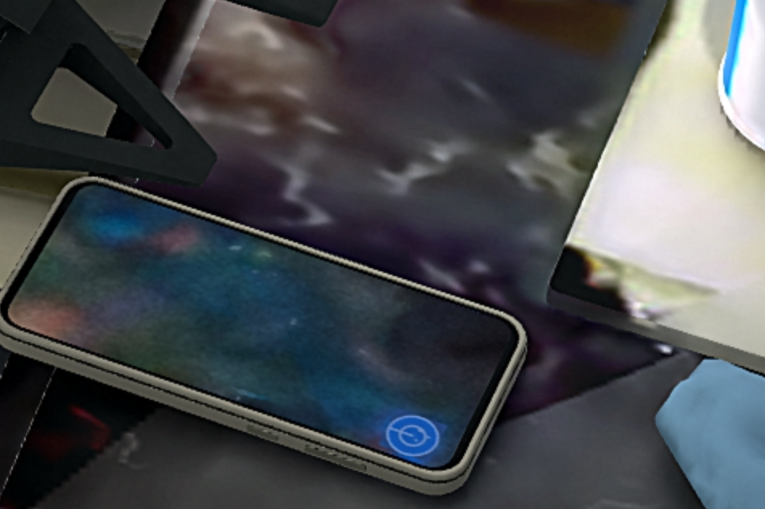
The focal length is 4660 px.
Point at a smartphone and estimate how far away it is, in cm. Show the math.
Location: (298, 382)
Edges: (22, 254), (497, 414)
Size in the image = sqrt((497 - 22)**2 + (414 - 254)**2) = 501 px
Physical size ~ 16.5 cm
Distance = focal length * physical size / size in the image = 4660 * 16.5 / 501 = 153.5 cm
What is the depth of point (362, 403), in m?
1.486
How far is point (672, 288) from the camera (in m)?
1.532
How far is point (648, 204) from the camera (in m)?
1.558
